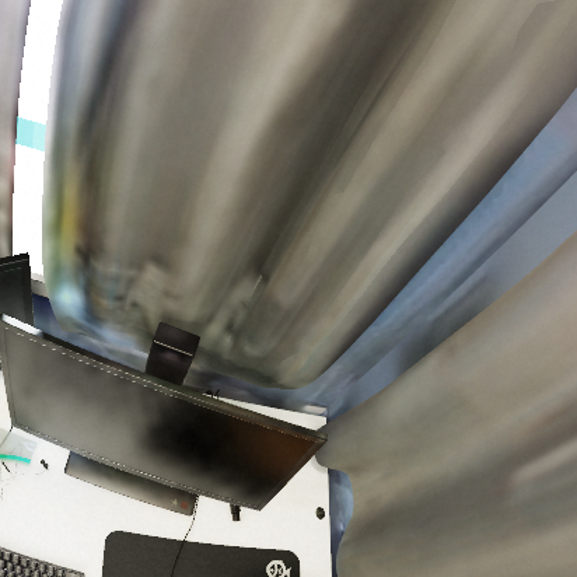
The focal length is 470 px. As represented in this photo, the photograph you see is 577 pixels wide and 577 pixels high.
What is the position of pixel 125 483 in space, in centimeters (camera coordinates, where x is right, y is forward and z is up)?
(-37.3, 93.3, -42.6)

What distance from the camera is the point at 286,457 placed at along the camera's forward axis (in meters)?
0.778

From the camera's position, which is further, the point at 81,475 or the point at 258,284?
the point at 81,475

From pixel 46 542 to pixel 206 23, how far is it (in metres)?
0.975

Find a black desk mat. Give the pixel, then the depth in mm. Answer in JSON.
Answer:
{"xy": [143, 573], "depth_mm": 832}

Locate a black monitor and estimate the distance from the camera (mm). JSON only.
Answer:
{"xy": [119, 446], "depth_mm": 818}

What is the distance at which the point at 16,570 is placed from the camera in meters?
0.703

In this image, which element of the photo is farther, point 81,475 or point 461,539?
point 81,475

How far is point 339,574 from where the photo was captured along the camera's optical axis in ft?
2.792

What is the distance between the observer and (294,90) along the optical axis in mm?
463

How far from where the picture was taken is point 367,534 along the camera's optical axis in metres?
0.813

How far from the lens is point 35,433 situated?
32.95 inches

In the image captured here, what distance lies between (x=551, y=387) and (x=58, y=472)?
974mm

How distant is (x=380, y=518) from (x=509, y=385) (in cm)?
41.9

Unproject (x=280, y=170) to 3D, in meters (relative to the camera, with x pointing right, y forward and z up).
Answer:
(-0.011, 0.570, 0.148)

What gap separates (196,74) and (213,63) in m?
0.023

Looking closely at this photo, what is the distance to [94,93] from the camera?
19.20 inches

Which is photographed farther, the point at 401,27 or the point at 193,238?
the point at 193,238

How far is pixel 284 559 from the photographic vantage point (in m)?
0.962
